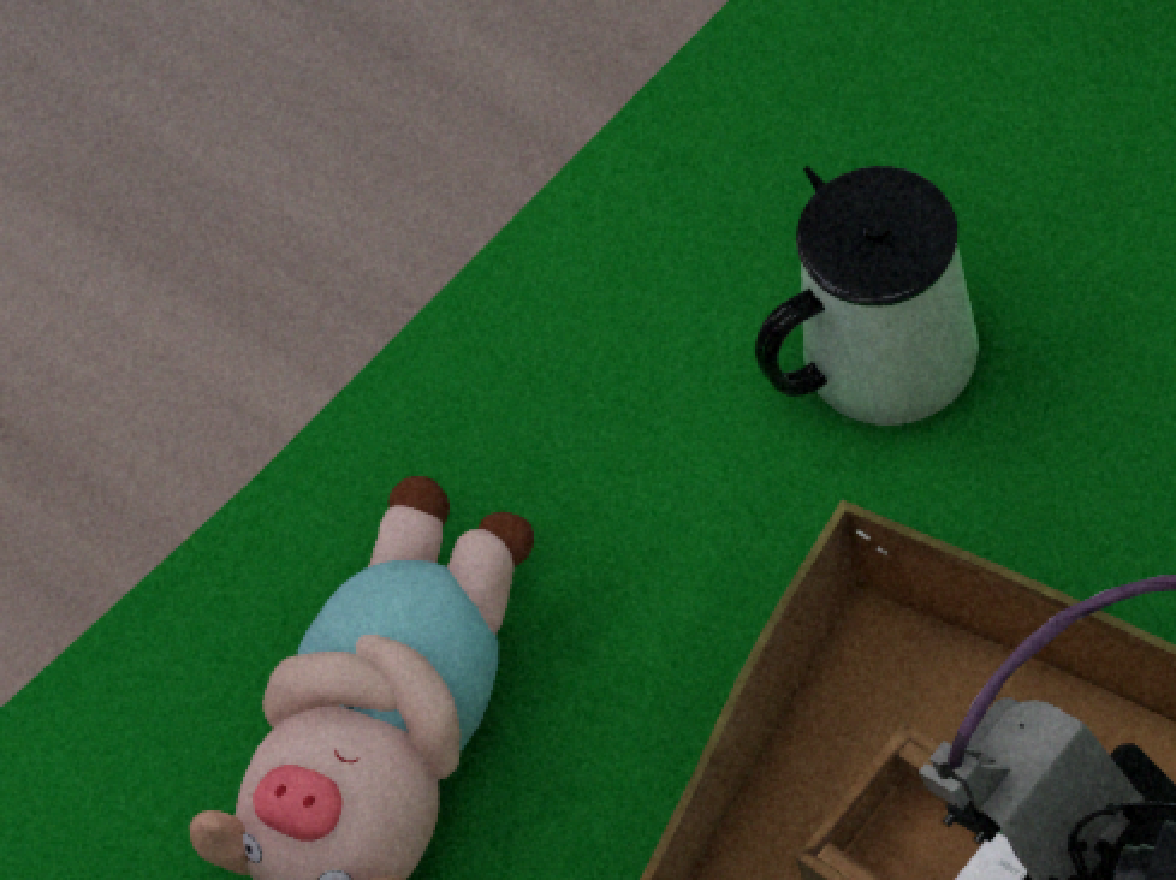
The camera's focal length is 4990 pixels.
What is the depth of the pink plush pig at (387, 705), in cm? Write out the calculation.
Real size ≈ 9.8 cm
Edges: (284, 660), (468, 740)
Size in the image = √((468 - 284)² + (740 - 660)²) = 201 px
Distance = focal length · real size / size in the image = 4990 · 9.8 / 201 = 243.3 cm
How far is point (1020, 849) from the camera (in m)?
2.066
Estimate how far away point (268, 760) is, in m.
2.353
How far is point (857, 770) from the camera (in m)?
2.407
